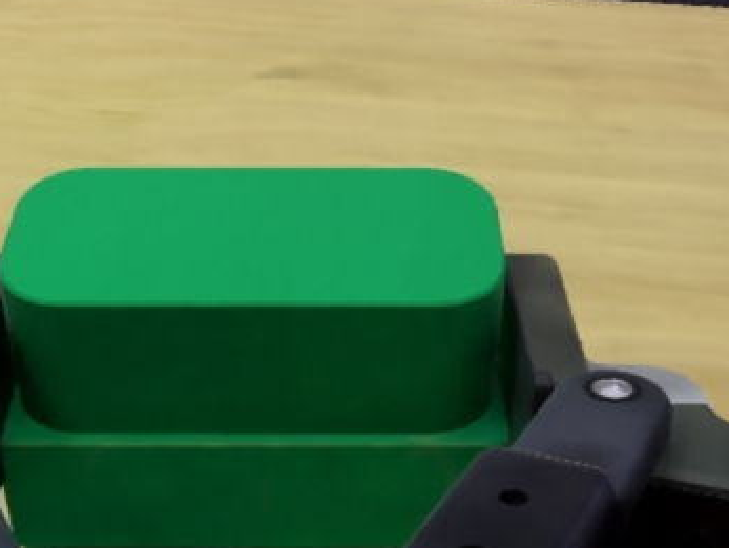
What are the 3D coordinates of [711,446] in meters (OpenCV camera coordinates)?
(0.035, 0.017, 0.141)

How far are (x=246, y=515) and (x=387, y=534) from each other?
18 millimetres

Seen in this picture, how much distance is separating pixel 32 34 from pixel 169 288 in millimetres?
232

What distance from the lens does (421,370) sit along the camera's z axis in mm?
163

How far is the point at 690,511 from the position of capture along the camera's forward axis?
136 mm

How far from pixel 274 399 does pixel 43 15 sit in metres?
0.242

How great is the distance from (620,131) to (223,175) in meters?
0.182

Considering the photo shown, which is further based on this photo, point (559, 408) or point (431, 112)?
point (431, 112)

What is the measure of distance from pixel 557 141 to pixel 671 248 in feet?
0.151

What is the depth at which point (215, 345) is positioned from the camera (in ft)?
0.525

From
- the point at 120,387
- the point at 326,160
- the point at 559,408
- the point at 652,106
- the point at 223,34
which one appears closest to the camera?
the point at 559,408

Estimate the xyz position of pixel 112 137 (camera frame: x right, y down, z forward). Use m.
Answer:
(-0.061, -0.033, 0.331)

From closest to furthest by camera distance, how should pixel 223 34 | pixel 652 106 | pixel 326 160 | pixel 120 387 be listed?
1. pixel 120 387
2. pixel 326 160
3. pixel 652 106
4. pixel 223 34

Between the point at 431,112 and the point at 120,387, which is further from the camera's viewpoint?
the point at 431,112

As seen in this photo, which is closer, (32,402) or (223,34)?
(32,402)

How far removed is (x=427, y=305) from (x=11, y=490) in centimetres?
5.8

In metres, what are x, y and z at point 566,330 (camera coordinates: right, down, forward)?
(0.023, 0.006, 0.159)

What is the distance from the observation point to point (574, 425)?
13.3cm

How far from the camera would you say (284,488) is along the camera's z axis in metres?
0.173

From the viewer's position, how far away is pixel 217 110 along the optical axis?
0.342 m

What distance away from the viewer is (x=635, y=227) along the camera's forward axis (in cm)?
30.8

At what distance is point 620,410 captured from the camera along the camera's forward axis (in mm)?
136

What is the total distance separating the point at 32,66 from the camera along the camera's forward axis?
0.357 meters
